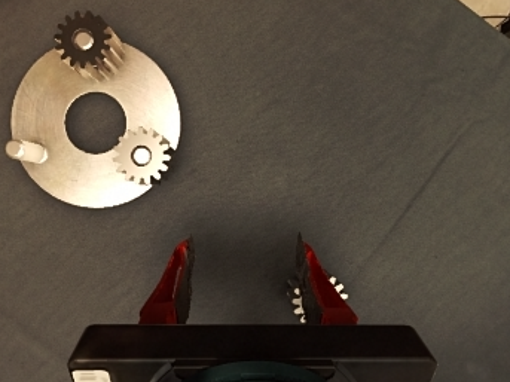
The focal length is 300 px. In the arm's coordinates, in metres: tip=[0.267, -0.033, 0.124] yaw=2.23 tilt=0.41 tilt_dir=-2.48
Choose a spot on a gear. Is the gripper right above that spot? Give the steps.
Gear: at (88, 63)
Spot straight below the gripper: (240, 231)
Offset right in the image ≈ -0.111 m
Offset up in the image ≈ 0.128 m
Image right, in the arm's axes = (cos(yaw), sin(yaw)) = (cos(2.23), sin(2.23)) = (-0.612, 0.790)
Image up, in the arm's axes = (-sin(yaw), cos(yaw)) = (-0.790, -0.612)
Move = offset right × image right + offset up × image up = -0.111 × (-0.612, 0.790) + 0.128 × (-0.790, -0.612) = (-0.033, -0.166) m
New position = tip + move = (0.267, -0.033) + (-0.033, -0.166) = (0.234, -0.199) m
Distance to move = √((-0.033)² + (-0.166)²) = 0.169 m
Lined up (within 0.02 m)? 0.169 ≥ 0.02, so no
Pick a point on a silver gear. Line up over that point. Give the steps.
Silver gear: at (158, 170)
Spot straight below the gripper: (240, 231)
Offset right in the image ≈ -0.060 m
Offset up in the image ≈ 0.049 m
Image right, in the arm's axes = (cos(yaw), sin(yaw)) = (cos(2.23), sin(2.23)) = (-0.612, 0.790)
Image up, in the arm's axes = (-sin(yaw), cos(yaw)) = (-0.790, -0.612)
Move = offset right × image right + offset up × image up = -0.060 × (-0.612, 0.790) + 0.049 × (-0.790, -0.612) = (-0.002, -0.077) m
New position = tip + move = (0.267, -0.033) + (-0.002, -0.077) = (0.265, -0.110) m
Distance to move = √((-0.002)² + (-0.077)²) = 0.077 m
Lined up before moving (within 0.02 m)? 0.077 ≥ 0.02, so no
